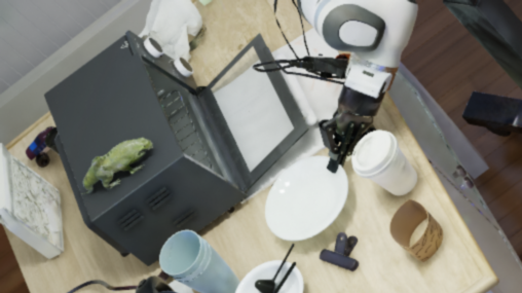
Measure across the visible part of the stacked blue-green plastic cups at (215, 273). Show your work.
True size ≈ 7.1 cm
Endpoints: (201, 292), (225, 261)
Size in the image = √((225 - 201)² + (292 - 261)²) = 39 px
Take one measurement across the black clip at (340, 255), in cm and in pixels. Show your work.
True size ≈ 5.5 cm
Endpoints: (336, 266), (347, 237)
Size in the image = √((347 - 336)² + (266 - 237)²) = 31 px
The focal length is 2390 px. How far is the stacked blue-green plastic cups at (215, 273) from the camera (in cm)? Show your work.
Distance from the camera = focal length · true size / size in the image = 2390 · 7.1 / 39 = 435.1 cm
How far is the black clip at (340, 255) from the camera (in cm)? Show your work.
Distance from the camera = focal length · true size / size in the image = 2390 · 5.5 / 31 = 424.0 cm
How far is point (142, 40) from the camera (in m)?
4.541
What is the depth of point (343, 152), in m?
4.302
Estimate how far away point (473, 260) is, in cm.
412.1
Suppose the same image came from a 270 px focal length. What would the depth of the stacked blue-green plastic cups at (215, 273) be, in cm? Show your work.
Distance from the camera = focal length · true size / size in the image = 270 · 7.1 / 39 = 49.2 cm
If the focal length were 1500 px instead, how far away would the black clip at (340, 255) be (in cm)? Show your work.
Distance from the camera = focal length · true size / size in the image = 1500 · 5.5 / 31 = 266.1 cm
